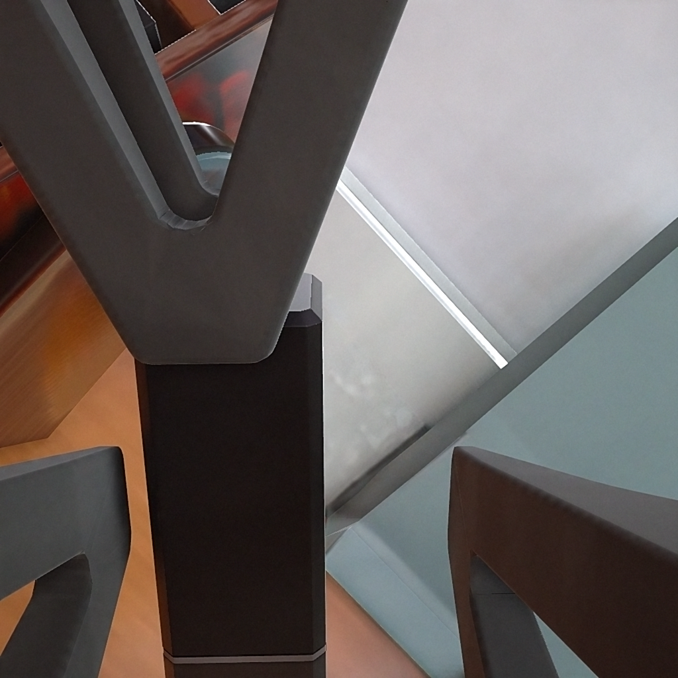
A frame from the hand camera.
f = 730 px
Question: Give the up/down error between the gripper's forward axis and pixel (x=197, y=60), measured in the wrist camera view. Answer in inches. Use a full sentence.
Answer: Measured in the wrist cam image, pixel (x=197, y=60)'s vertical distance from the end effector's aim line is 2 inches up.

Question: How far away along the pointing direction is pixel (x=51, y=267) from the gripper fingertips, in inches? Use a full sentence.
Answer: To be level with pixel (x=51, y=267), the gripper must still advance 4 inches.

Question: Would the tool's pointing direction hit within 2 inches of pixel (x=51, y=267)?
Answer: No.

Question: which way to nudge the arm for pixel (x=8, y=187), left or right
Use a full sentence.
Answer: Aligning the TCP with pixel (x=8, y=187) requires a shift to the left.

Question: How far must the arm move sideways so the gripper is aligned with pixel (x=197, y=60), in inches? Use a full sentence.
Answer: To line the gripper up with pixel (x=197, y=60), it needs to move 1 inch to the left.

Question: How far is pixel (x=197, y=60) in front of your fingers, counting only the gripper's forward direction, in inches? Use a full sentence.
Answer: The approach-axis offset between the TCP and pixel (x=197, y=60) is 5 inches.

